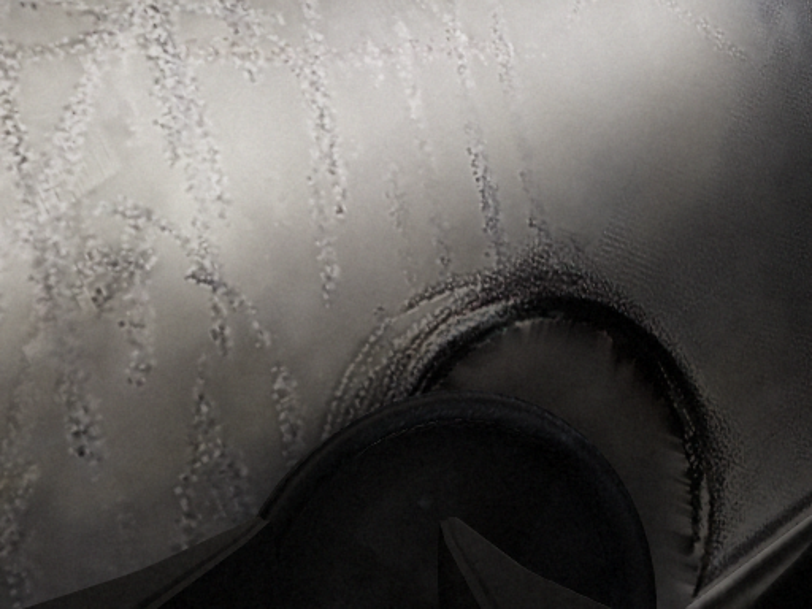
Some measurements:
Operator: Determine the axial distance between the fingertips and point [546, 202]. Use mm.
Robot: Close to 101mm.
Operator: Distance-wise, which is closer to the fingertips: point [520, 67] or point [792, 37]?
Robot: point [520, 67]
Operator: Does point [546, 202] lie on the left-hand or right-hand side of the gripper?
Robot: Right, judging by the image.
